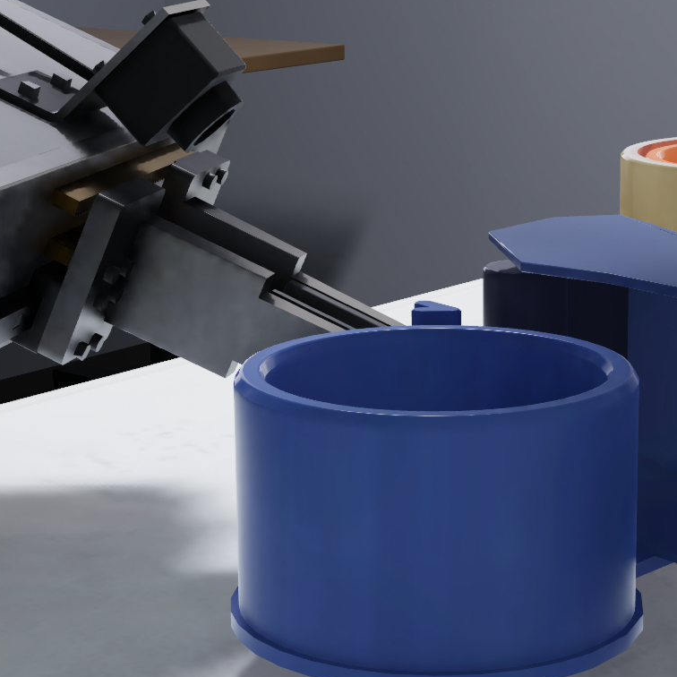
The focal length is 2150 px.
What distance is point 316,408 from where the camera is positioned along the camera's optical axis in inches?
14.49

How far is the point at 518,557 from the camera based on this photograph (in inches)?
14.46

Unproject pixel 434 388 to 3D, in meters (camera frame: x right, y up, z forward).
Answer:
(0.019, -0.010, 0.429)

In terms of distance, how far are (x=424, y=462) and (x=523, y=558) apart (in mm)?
25

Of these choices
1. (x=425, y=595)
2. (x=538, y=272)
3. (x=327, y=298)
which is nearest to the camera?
(x=425, y=595)

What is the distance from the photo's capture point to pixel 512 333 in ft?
1.388

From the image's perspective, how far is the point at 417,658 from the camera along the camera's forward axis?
369 mm

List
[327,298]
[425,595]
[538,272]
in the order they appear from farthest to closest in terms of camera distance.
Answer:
[327,298] → [538,272] → [425,595]

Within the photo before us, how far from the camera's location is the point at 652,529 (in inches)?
17.29

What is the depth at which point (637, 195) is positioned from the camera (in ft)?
2.293

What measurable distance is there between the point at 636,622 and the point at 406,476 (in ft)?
0.195

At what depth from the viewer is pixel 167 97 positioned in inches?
17.99

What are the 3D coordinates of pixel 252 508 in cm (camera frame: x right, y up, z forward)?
(-1.6, -3.0, 38.5)

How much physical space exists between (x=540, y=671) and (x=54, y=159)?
149 mm

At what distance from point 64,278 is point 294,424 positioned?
9.8cm

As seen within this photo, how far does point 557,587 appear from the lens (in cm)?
37.2

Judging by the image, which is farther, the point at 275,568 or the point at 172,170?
the point at 172,170

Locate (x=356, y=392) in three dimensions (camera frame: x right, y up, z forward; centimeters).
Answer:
(0.4, -1.1, 42.6)

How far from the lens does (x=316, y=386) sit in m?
0.420

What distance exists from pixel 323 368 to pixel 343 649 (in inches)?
2.65

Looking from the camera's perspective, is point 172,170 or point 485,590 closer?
point 485,590

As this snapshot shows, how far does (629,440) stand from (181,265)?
119mm
